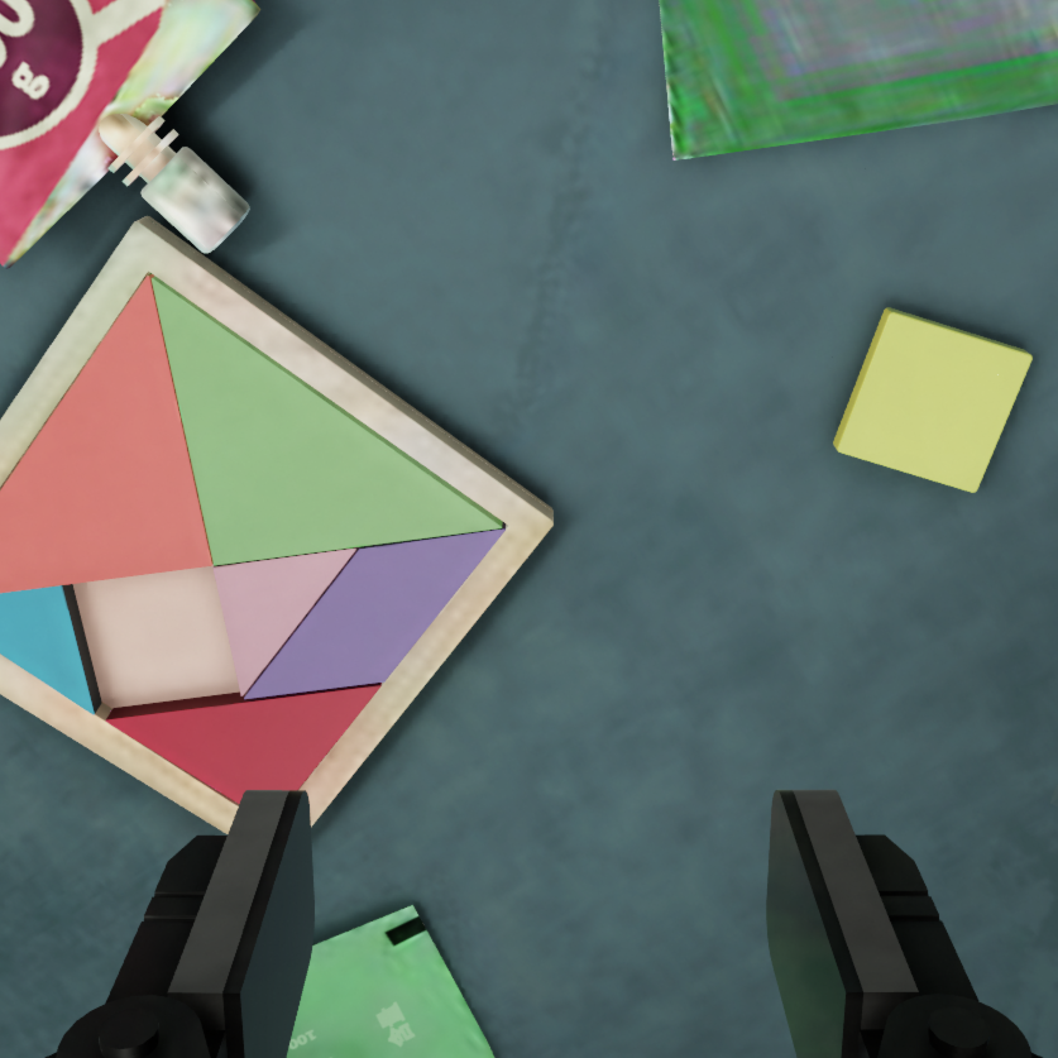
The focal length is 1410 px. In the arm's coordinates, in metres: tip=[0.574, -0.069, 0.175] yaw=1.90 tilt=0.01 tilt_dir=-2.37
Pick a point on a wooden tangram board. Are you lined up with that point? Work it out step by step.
Wooden tangram board: at (180, 613)
Going straight down, the gripper lands at: (540, 428)
Error right in the image ~ -0.089 m
Error up in the image ~ -0.047 m
Image right, in the arm's axes = (cos(yaw), sin(yaw)) = (cos(1.90), sin(1.90)) = (-0.323, 0.946)
Image up, in the arm's axes = (-sin(yaw), cos(yaw)) = (-0.946, -0.323)
Move = error right * image right + error up * image up = -0.089 * (-0.323, 0.946) + (-0.047) * (-0.946, -0.323) = (0.073, -0.069) m
Goal = tip + move = (0.574, -0.069) + (0.073, -0.069) = (0.647, -0.138) m
Length of the move = sqrt(0.073**2 + (-0.069)**2) = 0.100 m
Lined up (within 0.02 m)? 0.100 >= 0.02, so no
